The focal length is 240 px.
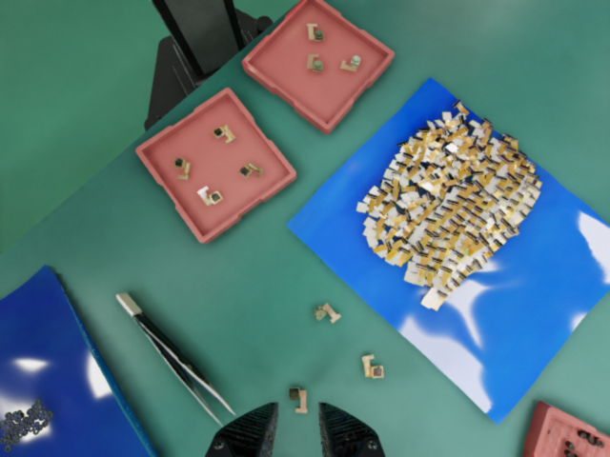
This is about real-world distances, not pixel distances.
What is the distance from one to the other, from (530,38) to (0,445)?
0.57 m

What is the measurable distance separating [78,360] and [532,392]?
0.35 metres

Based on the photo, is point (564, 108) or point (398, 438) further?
point (564, 108)

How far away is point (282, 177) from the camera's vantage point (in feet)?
0.67

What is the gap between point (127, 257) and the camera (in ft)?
0.66

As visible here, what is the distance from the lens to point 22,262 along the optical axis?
0.20m

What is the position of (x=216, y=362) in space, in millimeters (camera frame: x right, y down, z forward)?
(-71, 107, 190)

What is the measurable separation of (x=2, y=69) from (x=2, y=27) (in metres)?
0.21

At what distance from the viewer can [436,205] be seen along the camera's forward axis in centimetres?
20.4

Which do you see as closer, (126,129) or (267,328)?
(267,328)

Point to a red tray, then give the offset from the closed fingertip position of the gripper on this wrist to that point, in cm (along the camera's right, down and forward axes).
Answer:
(553, 415), offset (19.1, 1.3, 0.9)

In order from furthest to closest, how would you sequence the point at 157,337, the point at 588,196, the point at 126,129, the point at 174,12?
the point at 126,129, the point at 174,12, the point at 588,196, the point at 157,337

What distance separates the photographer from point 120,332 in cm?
19.2

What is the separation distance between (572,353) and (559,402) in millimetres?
39

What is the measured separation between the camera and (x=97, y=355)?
7.31 inches

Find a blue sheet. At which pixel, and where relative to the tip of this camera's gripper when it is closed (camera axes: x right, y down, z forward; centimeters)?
[496,254], offset (16.7, -10.6, 3.3)

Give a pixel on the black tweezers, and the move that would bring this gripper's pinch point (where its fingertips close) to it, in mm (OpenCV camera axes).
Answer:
(160, 341), offset (-106, -41, 14)

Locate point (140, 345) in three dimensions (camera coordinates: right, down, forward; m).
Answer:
(-0.133, 0.094, 0.191)

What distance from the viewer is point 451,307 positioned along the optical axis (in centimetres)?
19.5

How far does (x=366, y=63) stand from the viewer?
0.719 ft
